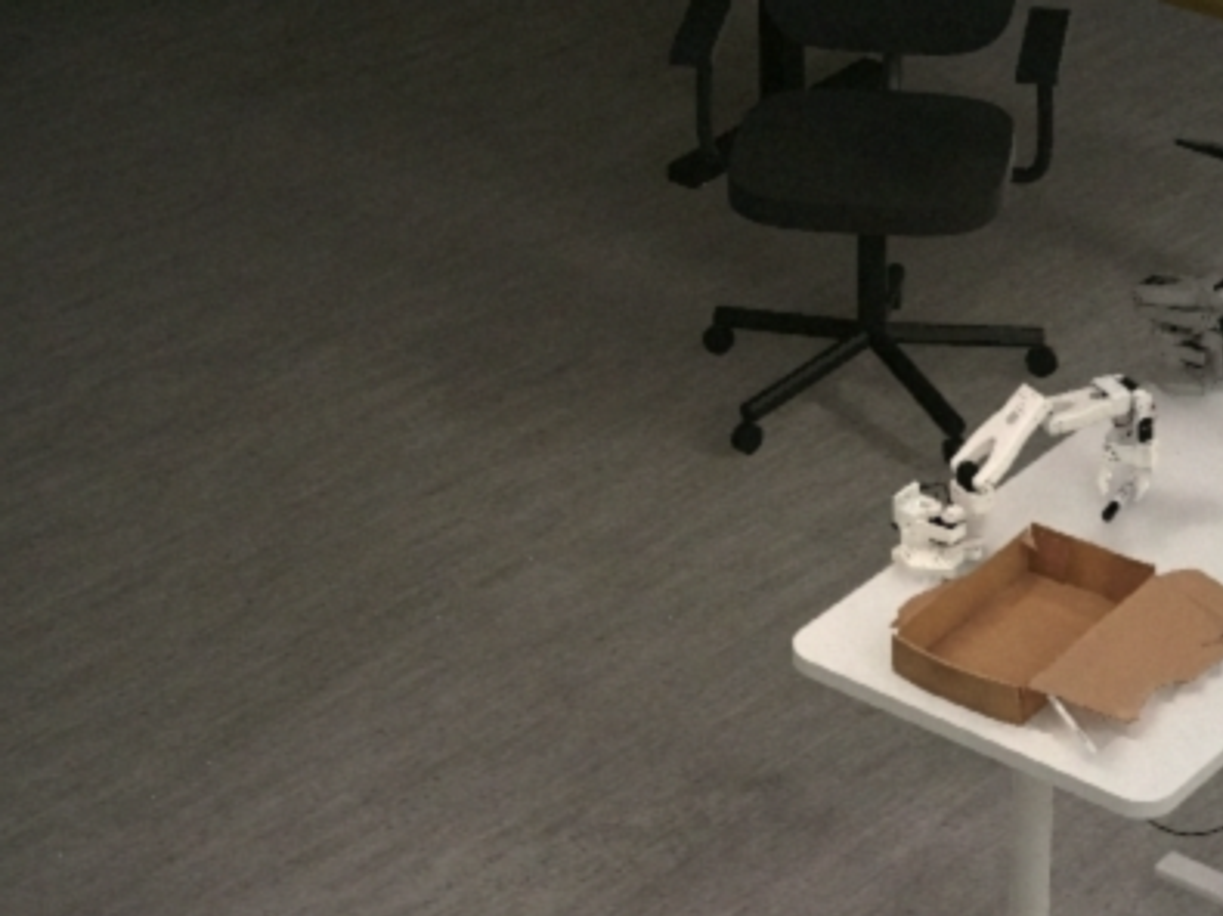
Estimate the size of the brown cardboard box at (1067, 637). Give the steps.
Physical size: about 35.9 cm
Edge pixels: (914, 594), (1198, 675)
Size in the image = sqrt((1198 - 914)^2 + (675 - 594)^2) = 295 px
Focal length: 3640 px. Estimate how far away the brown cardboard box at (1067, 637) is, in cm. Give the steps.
Depth = focal length * physical size / size in the image = 3640 * 35.9 / 295 = 443.0 cm
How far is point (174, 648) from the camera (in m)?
5.831
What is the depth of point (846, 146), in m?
6.259
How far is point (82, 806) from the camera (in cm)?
547.0
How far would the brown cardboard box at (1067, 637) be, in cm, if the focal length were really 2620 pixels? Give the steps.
Depth = focal length * physical size / size in the image = 2620 * 35.9 / 295 = 318.8 cm
